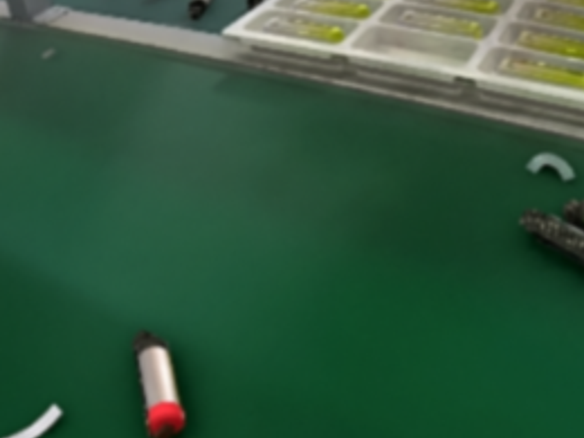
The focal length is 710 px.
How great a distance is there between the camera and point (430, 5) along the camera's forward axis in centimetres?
61.2

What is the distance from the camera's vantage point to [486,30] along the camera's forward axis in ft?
1.935

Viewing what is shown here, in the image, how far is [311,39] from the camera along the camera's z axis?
595 mm

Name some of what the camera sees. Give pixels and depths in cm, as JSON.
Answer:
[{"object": "silver battery", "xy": [158, 362], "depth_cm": 35.5}]

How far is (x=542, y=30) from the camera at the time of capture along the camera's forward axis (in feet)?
1.838

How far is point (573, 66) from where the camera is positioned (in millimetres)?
511

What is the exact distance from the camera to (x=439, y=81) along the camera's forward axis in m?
0.541
